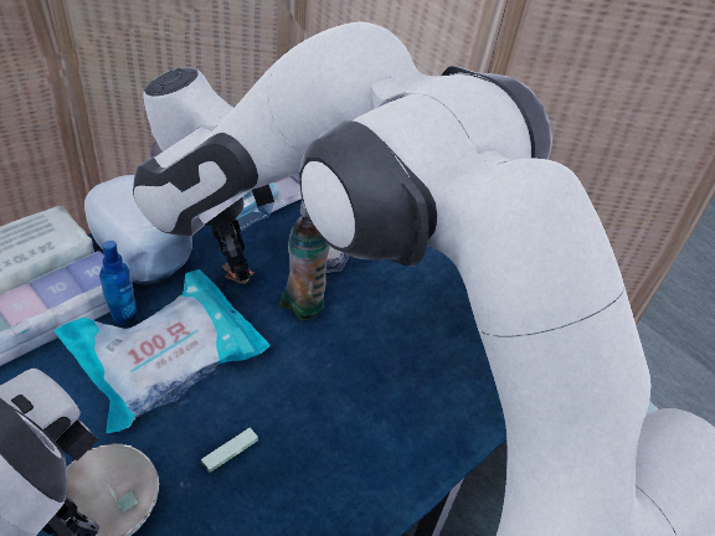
**What distance is the plastic drink bottle at pixel 304,267 from the camera at? (in centimetres) Roughly is fine.**
approx. 101 cm

**depth from camera for the white plastic package at pixel 155,344
(in centimetres) Roughly is fine.**
approx. 99 cm

**camera to the spot at 353,326 distance pls
(in centimetres) Roughly is fine.**
approx. 112 cm

**How far away from the viewer does the blue spray bottle at pixel 123,293 sit? (in centimetres) Roughly is fine.**
approx. 102 cm

**Quick one: depth of the spot at 665,314? (in centimetres) Roughly is fine.**
approx. 229 cm

